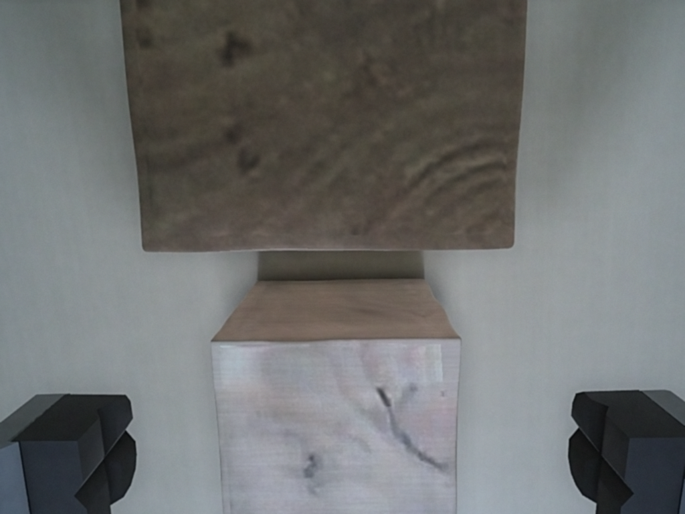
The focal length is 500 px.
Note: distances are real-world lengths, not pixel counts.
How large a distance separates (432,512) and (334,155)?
2.44 inches

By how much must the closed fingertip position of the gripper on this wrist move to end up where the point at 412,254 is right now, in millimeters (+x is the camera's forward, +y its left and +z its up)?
(26, -15, 31)

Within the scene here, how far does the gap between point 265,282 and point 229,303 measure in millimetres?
11

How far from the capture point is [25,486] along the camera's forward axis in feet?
0.238

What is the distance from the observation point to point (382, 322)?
0.087 metres

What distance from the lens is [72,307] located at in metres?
0.121

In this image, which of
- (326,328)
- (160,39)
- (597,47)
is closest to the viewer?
(160,39)

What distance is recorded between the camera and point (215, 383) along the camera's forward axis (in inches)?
3.20

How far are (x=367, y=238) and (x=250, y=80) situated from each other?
0.081 feet

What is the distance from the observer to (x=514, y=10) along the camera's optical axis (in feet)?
0.198

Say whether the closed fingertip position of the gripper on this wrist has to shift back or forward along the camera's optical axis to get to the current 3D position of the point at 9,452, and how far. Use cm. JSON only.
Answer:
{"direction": "back", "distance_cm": 2.1}

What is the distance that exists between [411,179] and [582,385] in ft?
0.286

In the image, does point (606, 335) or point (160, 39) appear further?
point (606, 335)

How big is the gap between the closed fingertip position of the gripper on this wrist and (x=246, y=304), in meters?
0.031

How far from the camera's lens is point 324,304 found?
0.323ft

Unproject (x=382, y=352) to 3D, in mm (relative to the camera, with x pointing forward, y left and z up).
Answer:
(80, -6, -15)

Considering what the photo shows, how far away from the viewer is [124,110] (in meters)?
0.112

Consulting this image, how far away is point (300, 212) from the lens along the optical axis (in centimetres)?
6.6

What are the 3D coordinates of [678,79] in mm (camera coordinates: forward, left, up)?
(109, -73, 39)

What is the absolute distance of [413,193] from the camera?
0.065m

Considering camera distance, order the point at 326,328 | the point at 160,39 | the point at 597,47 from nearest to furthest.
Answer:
1. the point at 160,39
2. the point at 326,328
3. the point at 597,47

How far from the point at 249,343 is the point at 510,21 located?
58 millimetres

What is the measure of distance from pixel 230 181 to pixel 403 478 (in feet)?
0.184

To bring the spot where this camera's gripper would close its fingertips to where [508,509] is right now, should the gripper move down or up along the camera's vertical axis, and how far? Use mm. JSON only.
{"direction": "down", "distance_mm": 35}

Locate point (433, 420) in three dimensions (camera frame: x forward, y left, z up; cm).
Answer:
(8.2, -1.5, -2.7)

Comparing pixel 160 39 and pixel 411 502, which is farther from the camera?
pixel 411 502
